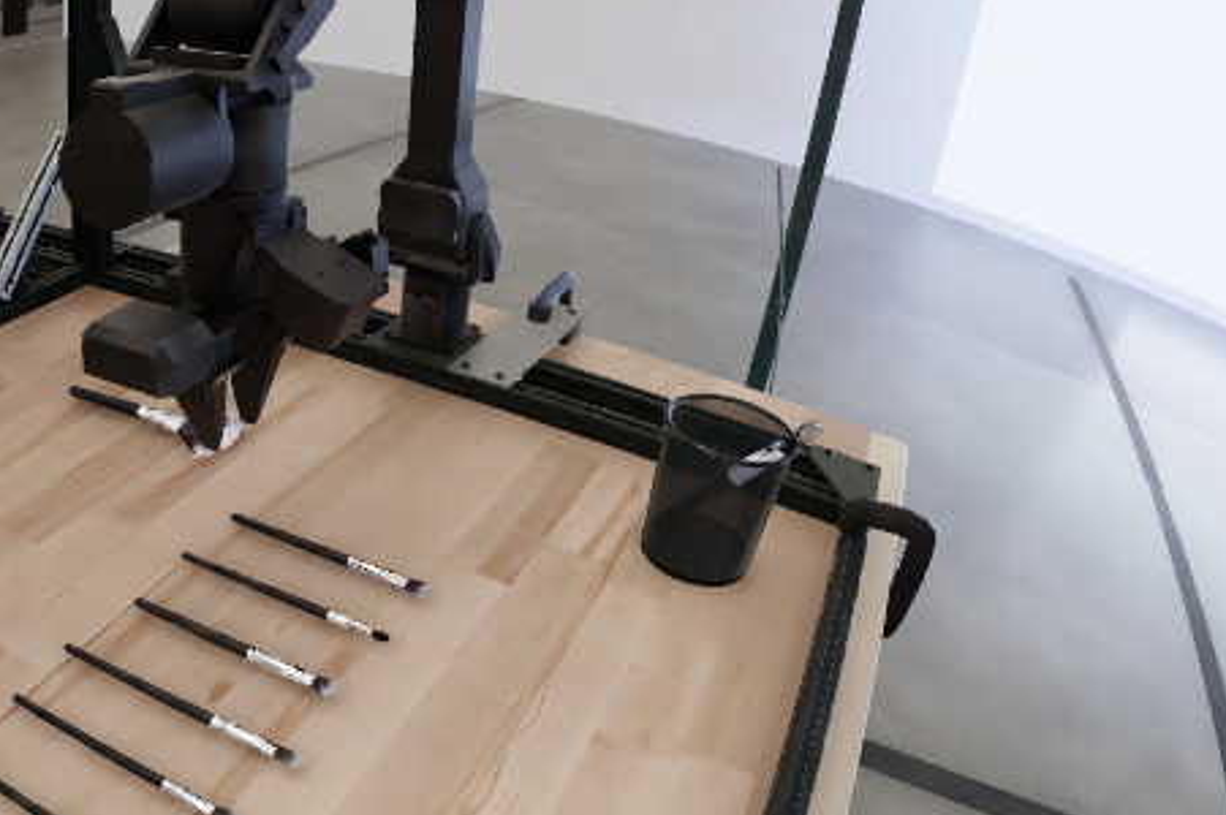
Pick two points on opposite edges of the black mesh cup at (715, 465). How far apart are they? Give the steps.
True size ~ 12.7 cm
Edges: (671, 575), (743, 399)
Size in pixels = sqrt((743 - 671)**2 + (575 - 399)**2) = 190 px
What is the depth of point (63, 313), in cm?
85.1
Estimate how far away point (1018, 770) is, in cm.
156.5
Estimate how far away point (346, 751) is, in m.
0.485
